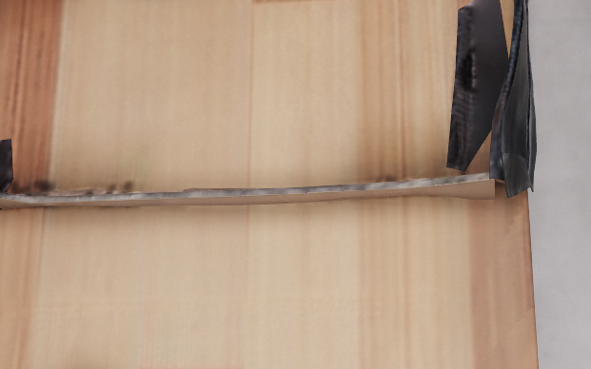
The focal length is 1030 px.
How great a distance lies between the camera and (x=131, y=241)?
11.36 inches

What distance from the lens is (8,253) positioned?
293mm

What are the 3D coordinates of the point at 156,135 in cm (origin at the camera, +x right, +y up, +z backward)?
(-4.0, 1.4, -29.7)

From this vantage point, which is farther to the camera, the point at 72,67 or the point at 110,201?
the point at 72,67

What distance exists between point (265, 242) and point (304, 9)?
71mm

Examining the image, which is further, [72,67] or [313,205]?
[72,67]

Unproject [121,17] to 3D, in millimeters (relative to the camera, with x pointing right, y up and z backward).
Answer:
(-52, 50, -311)

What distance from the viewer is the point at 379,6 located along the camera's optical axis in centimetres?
29.9

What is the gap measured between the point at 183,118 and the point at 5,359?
0.083 m

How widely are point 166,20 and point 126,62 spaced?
0.057 feet

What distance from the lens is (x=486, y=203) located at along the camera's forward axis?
276 millimetres

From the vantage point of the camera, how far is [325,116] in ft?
0.954

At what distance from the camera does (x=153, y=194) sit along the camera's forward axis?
267 millimetres

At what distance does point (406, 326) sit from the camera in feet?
0.883

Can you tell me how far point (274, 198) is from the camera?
0.269m

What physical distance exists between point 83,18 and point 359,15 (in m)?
0.084

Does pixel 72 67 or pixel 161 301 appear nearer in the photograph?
pixel 161 301
